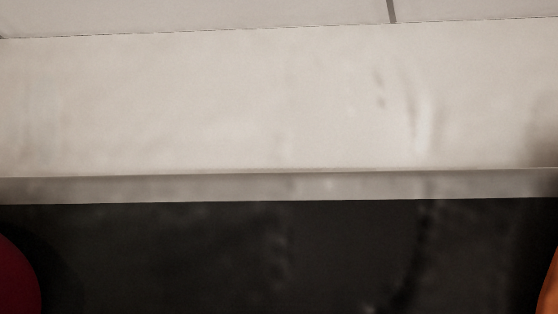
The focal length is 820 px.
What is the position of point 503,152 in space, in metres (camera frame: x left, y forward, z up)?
(-0.051, 0.184, 0.001)

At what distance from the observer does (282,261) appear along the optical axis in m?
0.184

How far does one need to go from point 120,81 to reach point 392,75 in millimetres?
67

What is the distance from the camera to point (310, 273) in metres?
0.183

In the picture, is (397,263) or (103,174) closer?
(397,263)

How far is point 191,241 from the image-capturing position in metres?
0.189

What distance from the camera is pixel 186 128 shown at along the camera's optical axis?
19.9 cm

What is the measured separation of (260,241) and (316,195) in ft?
0.054

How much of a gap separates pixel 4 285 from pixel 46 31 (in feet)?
0.212

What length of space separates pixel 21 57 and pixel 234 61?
5.5 cm

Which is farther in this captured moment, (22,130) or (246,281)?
(22,130)

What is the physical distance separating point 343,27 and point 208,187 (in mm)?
50

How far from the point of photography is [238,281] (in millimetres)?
185

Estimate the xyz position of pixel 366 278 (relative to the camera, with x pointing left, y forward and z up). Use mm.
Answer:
(-20, 180, -27)

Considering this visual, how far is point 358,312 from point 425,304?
0.015m

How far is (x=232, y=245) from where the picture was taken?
187 millimetres

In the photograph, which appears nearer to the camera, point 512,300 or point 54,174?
point 512,300

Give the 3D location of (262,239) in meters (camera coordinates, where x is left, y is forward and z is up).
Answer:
(0.004, 0.186, -0.019)

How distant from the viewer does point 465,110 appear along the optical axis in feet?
0.615

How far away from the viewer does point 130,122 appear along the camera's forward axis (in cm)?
20.2

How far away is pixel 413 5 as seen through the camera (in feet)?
0.603
